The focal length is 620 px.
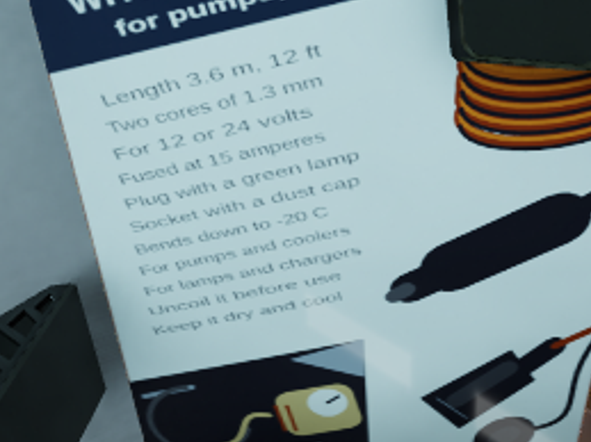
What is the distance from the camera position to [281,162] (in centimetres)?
10.9

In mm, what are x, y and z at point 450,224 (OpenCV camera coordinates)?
(29, 1, 113)

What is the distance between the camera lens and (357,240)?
0.12m

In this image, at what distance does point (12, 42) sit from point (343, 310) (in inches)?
3.61

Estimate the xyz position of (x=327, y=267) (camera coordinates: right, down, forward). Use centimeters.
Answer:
(0.7, 0.9, 12.1)

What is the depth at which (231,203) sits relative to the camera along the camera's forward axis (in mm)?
115

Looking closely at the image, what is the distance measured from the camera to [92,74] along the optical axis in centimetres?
10.4

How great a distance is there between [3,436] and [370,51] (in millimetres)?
79

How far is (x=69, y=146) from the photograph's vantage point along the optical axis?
113mm

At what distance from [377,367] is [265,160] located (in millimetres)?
54

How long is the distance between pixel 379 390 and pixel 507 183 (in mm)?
57

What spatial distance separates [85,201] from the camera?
0.12 m

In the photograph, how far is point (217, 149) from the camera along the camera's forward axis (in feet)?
0.36

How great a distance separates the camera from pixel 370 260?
4.69 inches

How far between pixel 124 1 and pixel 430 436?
112 millimetres

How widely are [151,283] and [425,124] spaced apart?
0.204ft

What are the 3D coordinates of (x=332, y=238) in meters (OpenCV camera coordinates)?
(0.007, 0.003, 0.117)

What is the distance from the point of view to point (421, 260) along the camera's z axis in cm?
11.8
